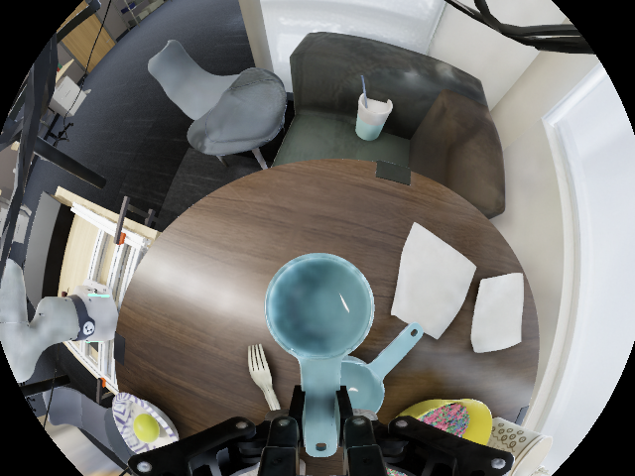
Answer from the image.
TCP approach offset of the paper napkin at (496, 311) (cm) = 14.5
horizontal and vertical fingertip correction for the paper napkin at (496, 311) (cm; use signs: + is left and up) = -27.2, 0.9
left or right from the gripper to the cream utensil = left
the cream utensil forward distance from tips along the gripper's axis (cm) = 12.6
